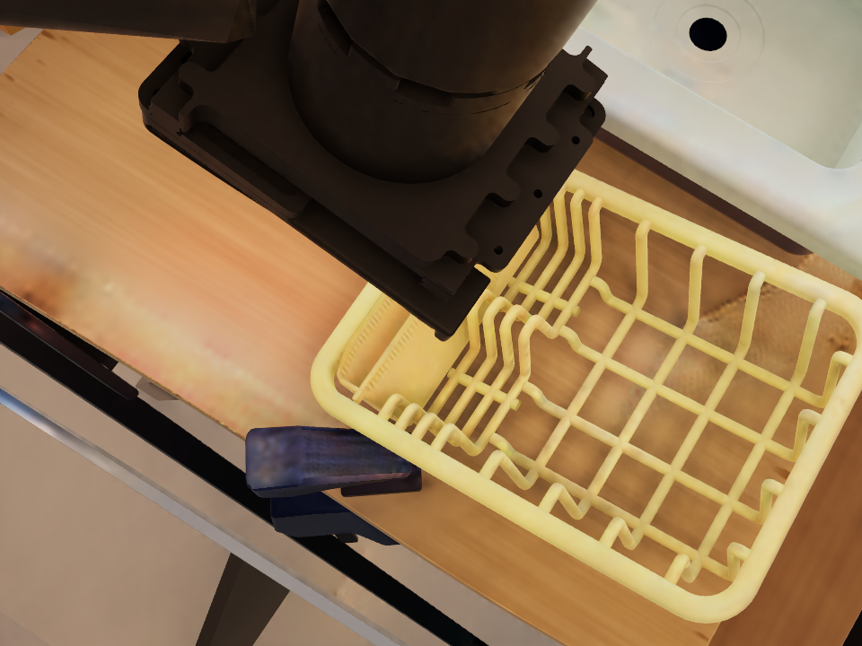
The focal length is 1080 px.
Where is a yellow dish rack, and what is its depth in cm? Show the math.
Pixel: (400, 346)
Edges: (512, 521), (671, 213)
Apparent size = sqrt((671 - 512)^2 + (521 - 213)^2) = 347 px
Physical size: about 13.1 cm
Distance from the camera = focal length * physical size / apparent size = 1080 * 13.1 / 347 = 40.8 cm
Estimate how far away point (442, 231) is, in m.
0.27
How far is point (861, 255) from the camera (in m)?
0.39
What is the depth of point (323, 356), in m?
0.40
